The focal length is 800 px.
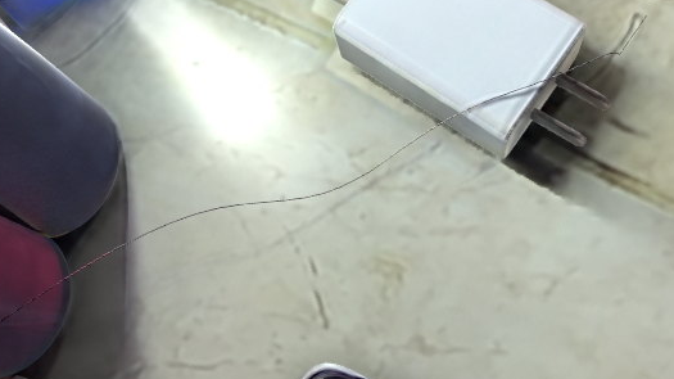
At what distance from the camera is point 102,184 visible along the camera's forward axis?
9.37 inches

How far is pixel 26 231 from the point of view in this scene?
22.2 centimetres

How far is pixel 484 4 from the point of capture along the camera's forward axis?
0.221 m

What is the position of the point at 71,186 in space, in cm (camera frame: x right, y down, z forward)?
(-7.6, -0.1, 22.6)

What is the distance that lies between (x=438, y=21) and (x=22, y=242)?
5.07 inches

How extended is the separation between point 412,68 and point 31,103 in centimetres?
10.0

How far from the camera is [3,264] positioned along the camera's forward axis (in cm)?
20.1

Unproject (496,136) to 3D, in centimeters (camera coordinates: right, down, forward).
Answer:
(4.3, -1.4, 21.6)

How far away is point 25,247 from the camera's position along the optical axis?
0.215m

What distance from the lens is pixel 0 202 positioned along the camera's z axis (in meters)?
0.216

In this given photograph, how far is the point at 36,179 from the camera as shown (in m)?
0.214

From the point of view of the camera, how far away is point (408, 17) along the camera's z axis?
0.731ft

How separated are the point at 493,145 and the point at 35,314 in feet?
0.444

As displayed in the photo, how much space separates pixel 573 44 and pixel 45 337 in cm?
16.9

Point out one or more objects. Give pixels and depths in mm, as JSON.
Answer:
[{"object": "white charger plug", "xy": [407, 34], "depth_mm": 222}]
